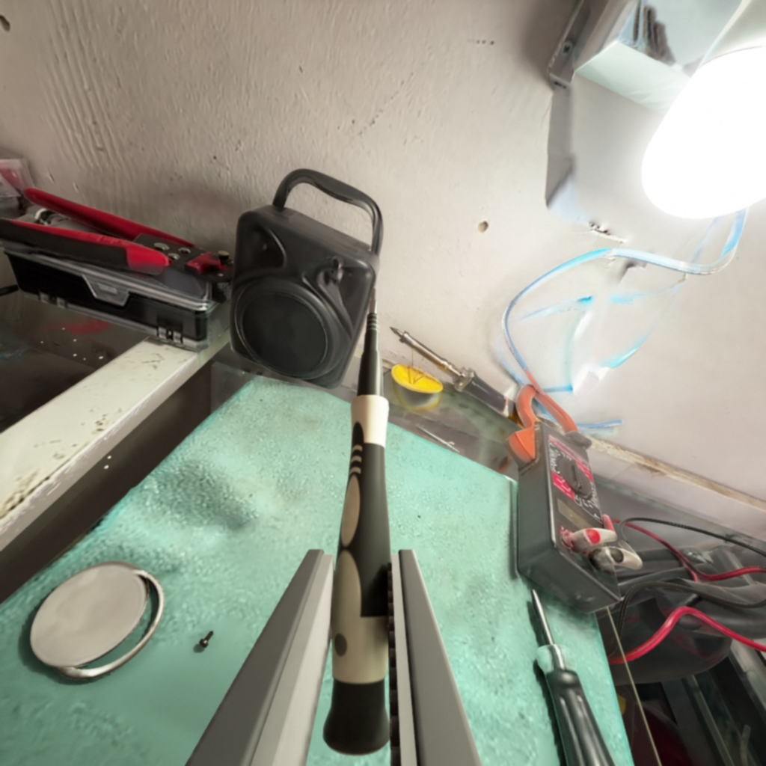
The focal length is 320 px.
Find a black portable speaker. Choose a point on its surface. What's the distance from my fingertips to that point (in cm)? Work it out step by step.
Where the fingertips would meet: at (360, 592), depth ≈ 8.9 cm
Black portable speaker: at (290, 316), depth ≈ 24.9 cm
Forward = object depth − fingertip depth = 24.9 − 8.9 = 16.0 cm
Right of the fingertips ≈ -6.5 cm
Down from the fingertips ≈ -11.0 cm
Distance = √(forward² + right² + down²) = √(16.0² + (-6.5)² + (-11.0)²) = 20.5 cm
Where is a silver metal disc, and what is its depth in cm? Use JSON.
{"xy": [106, 613], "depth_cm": 14.2}
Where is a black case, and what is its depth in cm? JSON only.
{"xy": [191, 328], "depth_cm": 27.4}
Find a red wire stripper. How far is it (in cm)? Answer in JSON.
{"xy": [176, 265], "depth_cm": 25.5}
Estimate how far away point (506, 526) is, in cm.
25.4
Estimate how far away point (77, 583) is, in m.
0.146
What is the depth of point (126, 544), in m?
0.166
